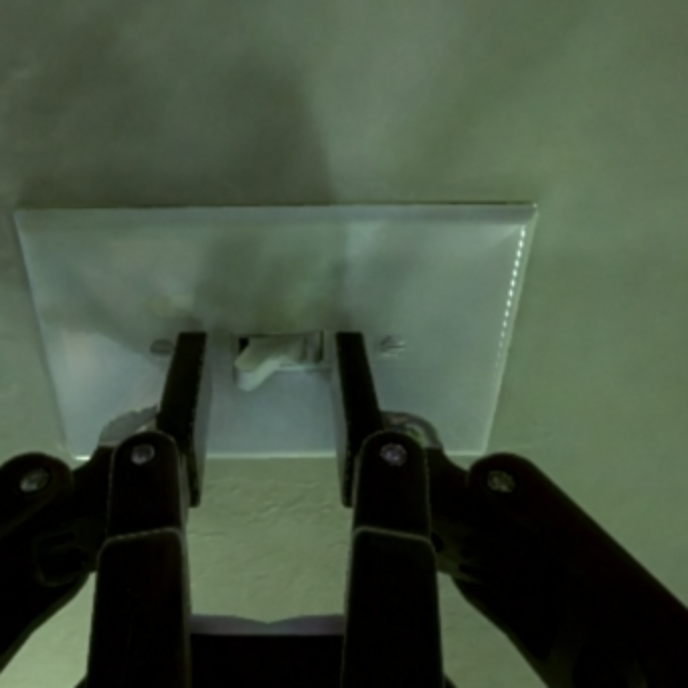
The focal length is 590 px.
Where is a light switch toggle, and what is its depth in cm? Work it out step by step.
Pixel: (268, 357)
Opposite edges: (233, 377), (294, 338)
Apparent size = √((294 − 233)² + (377 − 338)²) = 72 px
True size ≈ 1.9 cm
Depth = focal length × true size / apparent size = 590 × 1.9 / 72 = 15.6 cm
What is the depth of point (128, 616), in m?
0.076
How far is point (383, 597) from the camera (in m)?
0.079
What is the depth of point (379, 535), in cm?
8.8
